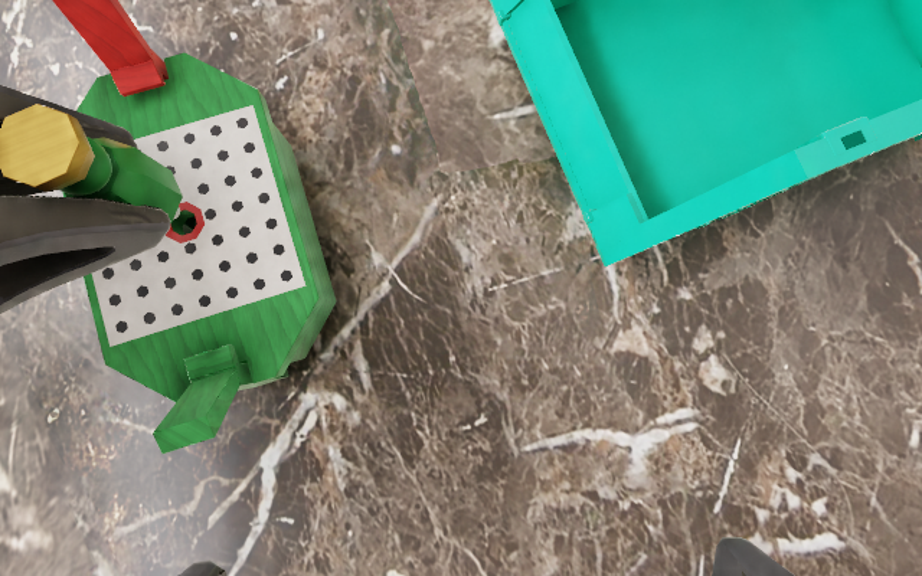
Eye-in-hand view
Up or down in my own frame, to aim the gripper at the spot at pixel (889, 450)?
down
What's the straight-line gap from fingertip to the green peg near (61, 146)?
11.8 centimeters
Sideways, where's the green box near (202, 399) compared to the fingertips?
left: 7.2 centimeters
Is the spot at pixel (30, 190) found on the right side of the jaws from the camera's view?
no
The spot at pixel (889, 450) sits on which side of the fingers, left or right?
right
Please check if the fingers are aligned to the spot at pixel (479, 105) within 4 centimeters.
no
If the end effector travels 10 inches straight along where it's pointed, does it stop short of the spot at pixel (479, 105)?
no
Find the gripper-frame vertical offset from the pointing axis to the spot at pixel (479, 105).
up: 6.5 centimeters
